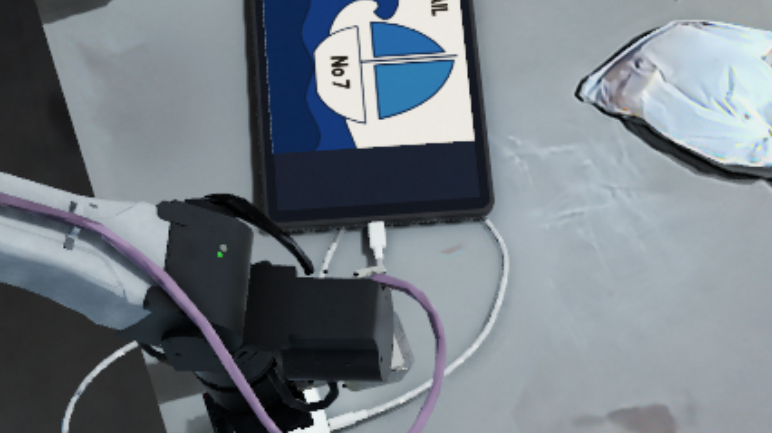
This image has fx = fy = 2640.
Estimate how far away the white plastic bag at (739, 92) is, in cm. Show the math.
Actual size: about 10.3 cm
Edge pixels: (716, 161), (761, 30)
Size in the image = sqrt((761 - 716)^2 + (161 - 30)^2) = 139 px
Distance from the camera = focal length * actual size / size in the image = 2640 * 10.3 / 139 = 195.6 cm
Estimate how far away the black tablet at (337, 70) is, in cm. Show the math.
Actual size: about 16.2 cm
Edge pixels: (255, 76), (479, 61)
Size in the image = sqrt((479 - 255)^2 + (76 - 61)^2) = 225 px
Distance from the camera = focal length * actual size / size in the image = 2640 * 16.2 / 225 = 190.1 cm
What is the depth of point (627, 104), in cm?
189.7
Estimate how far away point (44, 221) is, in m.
1.442
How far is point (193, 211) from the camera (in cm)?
149.5
